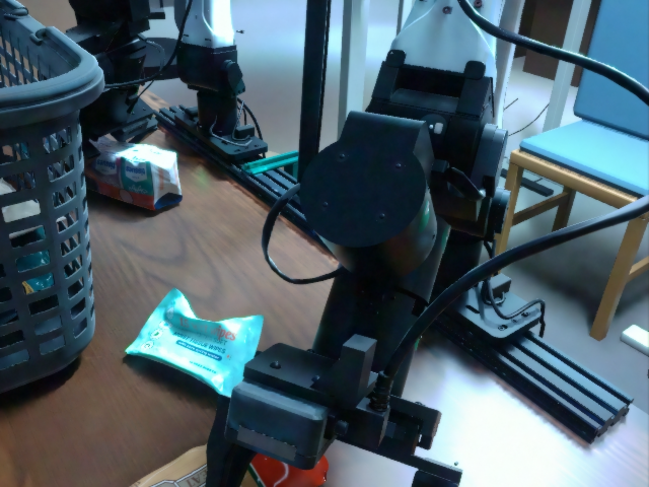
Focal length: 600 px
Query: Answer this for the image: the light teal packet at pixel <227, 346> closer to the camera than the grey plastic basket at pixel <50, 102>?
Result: No
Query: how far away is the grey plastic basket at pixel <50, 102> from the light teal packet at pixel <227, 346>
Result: 10 inches
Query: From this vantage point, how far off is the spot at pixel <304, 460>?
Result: 10 inches
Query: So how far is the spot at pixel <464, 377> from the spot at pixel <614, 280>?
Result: 50 inches
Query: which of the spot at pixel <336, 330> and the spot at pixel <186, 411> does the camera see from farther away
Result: The spot at pixel <186, 411>
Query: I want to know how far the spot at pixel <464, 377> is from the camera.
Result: 22 inches
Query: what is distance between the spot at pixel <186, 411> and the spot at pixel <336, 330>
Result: 10 inches
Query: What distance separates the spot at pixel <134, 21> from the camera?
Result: 27 inches
